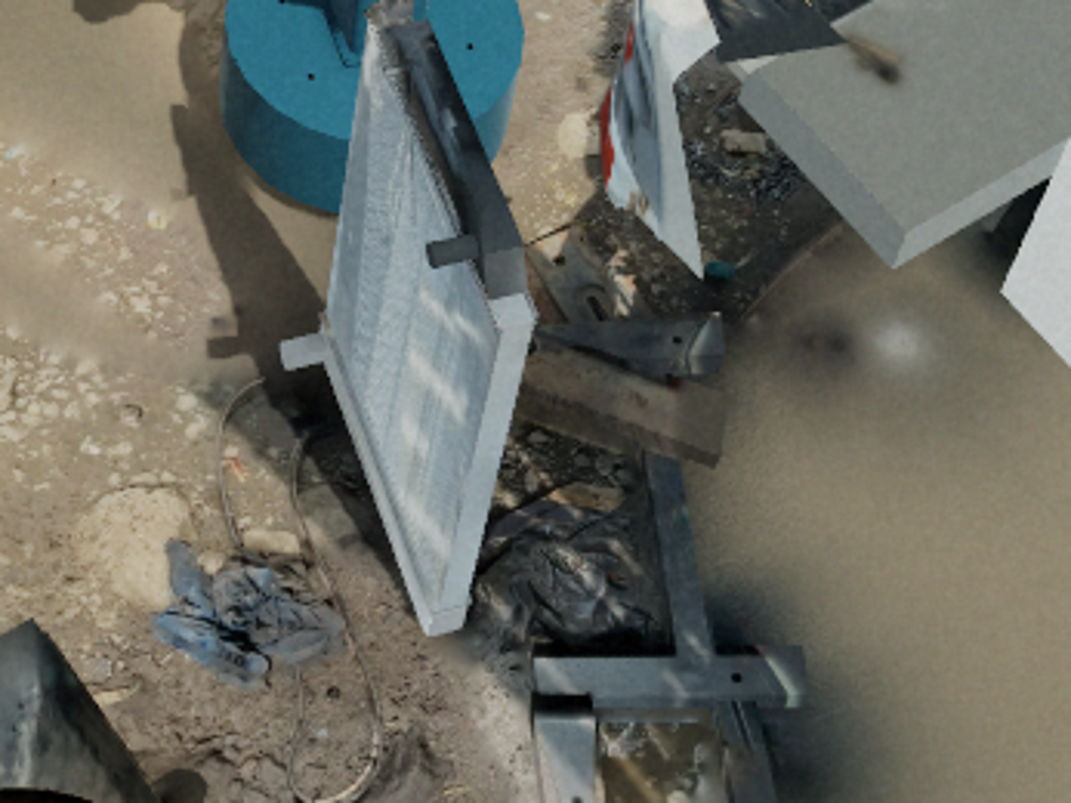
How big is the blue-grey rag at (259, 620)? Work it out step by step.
Actual size ≈ 28.8 cm
Edge pixels: (170, 576), (320, 651)
Size in the image = √((320 − 170)² + (651 − 576)²) = 168 px
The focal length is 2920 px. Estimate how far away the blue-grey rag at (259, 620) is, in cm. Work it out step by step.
Distance from the camera = focal length × actual size / size in the image = 2920 × 28.8 / 168 = 500.6 cm
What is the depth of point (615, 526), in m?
5.148
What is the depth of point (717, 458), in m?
5.203
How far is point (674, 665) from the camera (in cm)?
497.0
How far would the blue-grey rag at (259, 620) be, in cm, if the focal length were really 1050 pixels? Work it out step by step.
Distance from the camera = focal length × actual size / size in the image = 1050 × 28.8 / 168 = 180.0 cm
